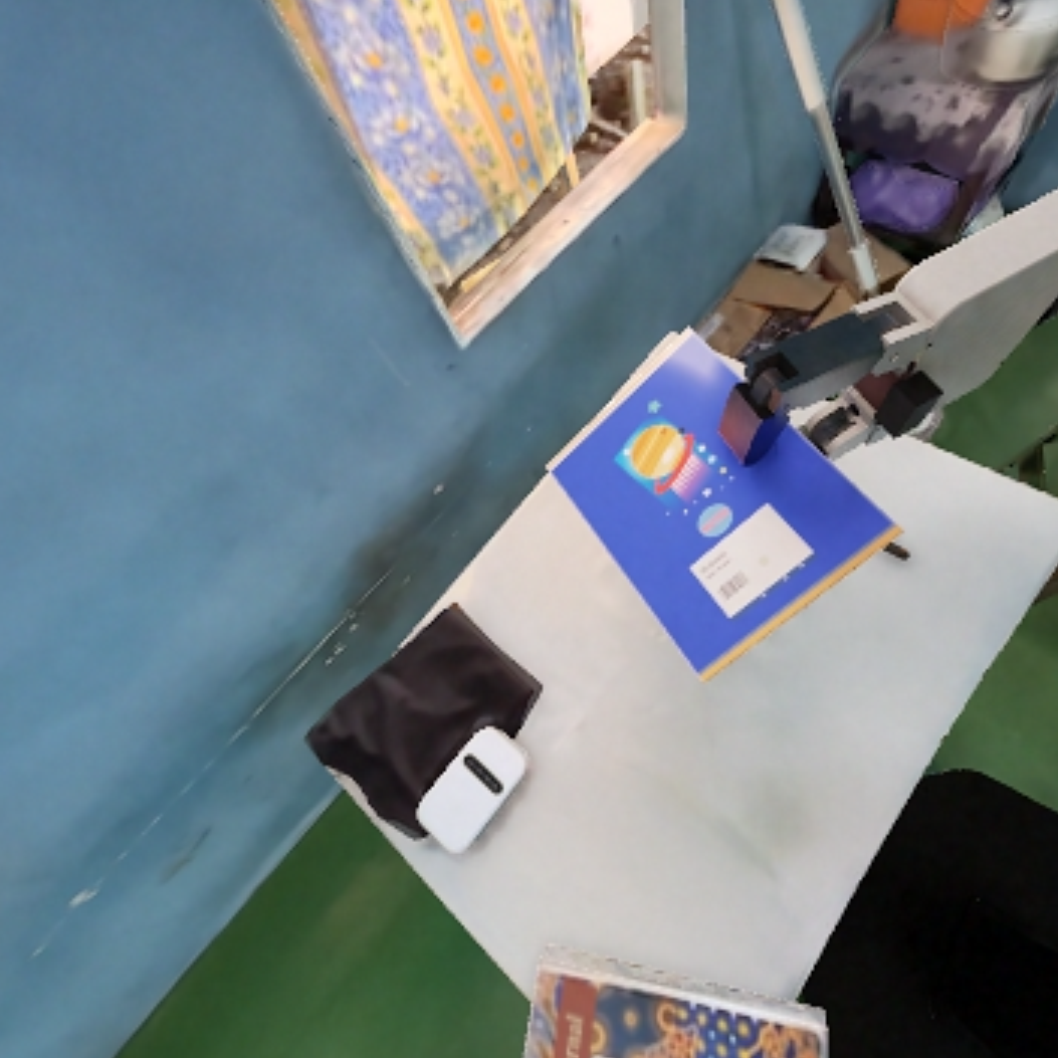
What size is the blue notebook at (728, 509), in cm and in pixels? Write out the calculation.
Actual span ≈ 22.4 cm
Edges: (632, 382), (803, 608)
Span in the image = √((803 − 632)² + (608 − 382)²) = 283 px
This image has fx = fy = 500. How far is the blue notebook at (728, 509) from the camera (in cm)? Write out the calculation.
Distance from the camera = focal length × actual span / span in the image = 500 × 22.4 / 283 = 39.6 cm
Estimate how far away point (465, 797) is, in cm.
47.4
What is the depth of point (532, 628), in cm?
54.5
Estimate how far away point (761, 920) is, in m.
0.410
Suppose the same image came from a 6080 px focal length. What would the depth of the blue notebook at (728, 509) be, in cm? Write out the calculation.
Distance from the camera = focal length × actual span / span in the image = 6080 × 22.4 / 283 = 481.2 cm
